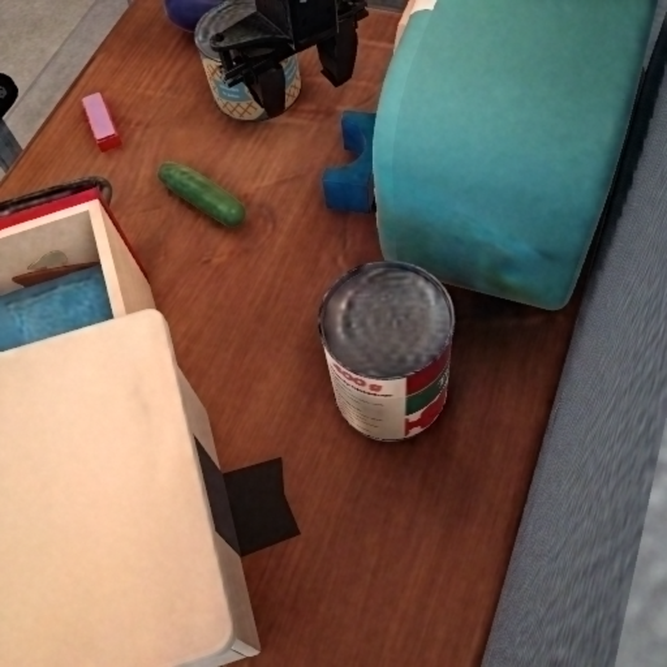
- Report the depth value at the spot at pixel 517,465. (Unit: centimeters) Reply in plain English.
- I'd say 38.9 cm.
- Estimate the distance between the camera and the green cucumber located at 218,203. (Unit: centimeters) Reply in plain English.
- Around 46.9 cm.
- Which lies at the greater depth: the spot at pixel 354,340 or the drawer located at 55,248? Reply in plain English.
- Farther: the drawer located at 55,248
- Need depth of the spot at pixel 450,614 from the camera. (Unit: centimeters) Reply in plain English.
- I'd estimate 35.7 cm.
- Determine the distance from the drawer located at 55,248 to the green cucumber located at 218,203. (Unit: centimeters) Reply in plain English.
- My estimate is 10.8 cm.
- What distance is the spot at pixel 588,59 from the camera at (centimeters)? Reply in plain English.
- Its depth is about 31.7 cm.
